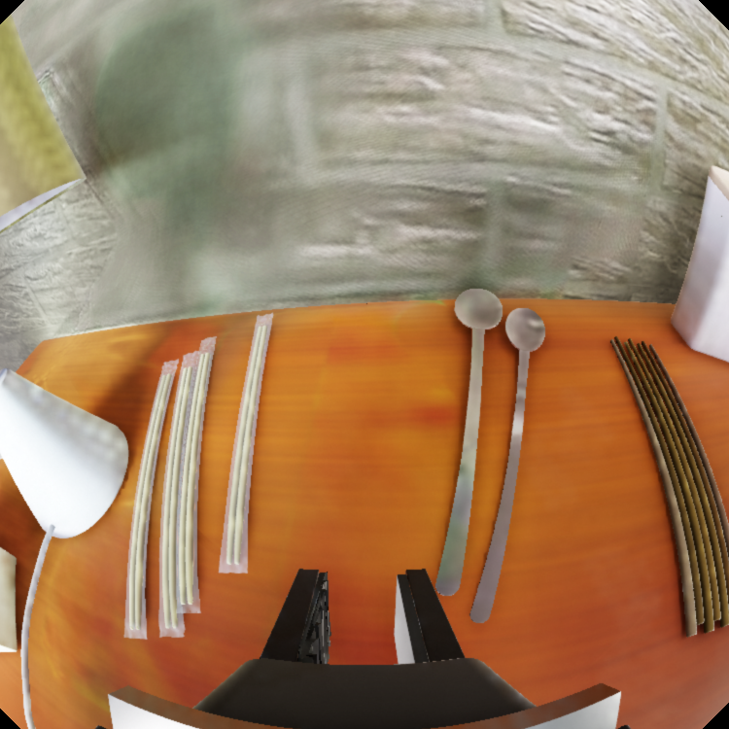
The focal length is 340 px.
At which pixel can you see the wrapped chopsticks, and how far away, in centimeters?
(169,540), 14.8 centimeters

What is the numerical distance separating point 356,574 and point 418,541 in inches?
1.31

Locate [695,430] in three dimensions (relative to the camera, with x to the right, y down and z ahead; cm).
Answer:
(22.4, 4.4, 15.2)

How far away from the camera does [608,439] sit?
0.169 m

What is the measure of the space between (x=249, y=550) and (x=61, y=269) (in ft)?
1.418

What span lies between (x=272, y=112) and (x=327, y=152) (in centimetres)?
5.6

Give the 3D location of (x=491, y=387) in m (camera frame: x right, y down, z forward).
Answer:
(0.083, 0.015, 0.214)

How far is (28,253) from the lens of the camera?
0.291 m

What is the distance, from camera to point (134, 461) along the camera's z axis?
196mm

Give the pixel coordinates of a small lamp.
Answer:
[55, 479]

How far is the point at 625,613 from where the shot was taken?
9.6cm

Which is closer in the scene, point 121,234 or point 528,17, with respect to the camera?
point 528,17

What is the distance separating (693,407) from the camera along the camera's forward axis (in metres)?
0.170

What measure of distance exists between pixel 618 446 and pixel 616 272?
0.679 ft

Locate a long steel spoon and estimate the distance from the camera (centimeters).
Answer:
[525,327], 25.1 centimeters

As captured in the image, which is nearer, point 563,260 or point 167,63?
point 167,63

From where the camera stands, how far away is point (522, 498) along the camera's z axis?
0.508ft

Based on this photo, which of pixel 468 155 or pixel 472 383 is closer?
pixel 472 383

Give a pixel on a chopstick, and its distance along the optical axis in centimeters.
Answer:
(659, 433), 15.9 centimeters

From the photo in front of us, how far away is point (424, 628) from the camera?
0.212 ft

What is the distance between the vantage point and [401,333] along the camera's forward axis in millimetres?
266
